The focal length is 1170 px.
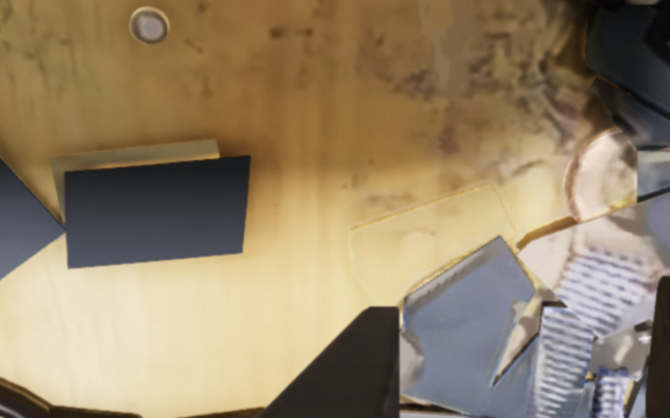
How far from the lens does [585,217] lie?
0.278 m

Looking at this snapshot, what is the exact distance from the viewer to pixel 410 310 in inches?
11.62

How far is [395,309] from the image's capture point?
0.098 meters

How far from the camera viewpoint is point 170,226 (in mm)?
282

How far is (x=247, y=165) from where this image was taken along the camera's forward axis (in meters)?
0.273

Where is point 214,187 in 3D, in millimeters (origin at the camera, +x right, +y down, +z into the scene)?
(-28, -5, 276)

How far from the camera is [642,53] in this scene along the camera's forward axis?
0.251 meters

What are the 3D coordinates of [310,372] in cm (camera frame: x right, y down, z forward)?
(-0.2, 1.1, 7.8)

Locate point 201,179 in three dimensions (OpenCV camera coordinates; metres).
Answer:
(-0.031, -0.007, 0.276)

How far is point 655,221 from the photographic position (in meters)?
0.271

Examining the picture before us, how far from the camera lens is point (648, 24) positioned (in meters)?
0.247

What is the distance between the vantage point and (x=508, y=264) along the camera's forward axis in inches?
11.25

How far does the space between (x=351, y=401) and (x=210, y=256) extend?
8.50 inches
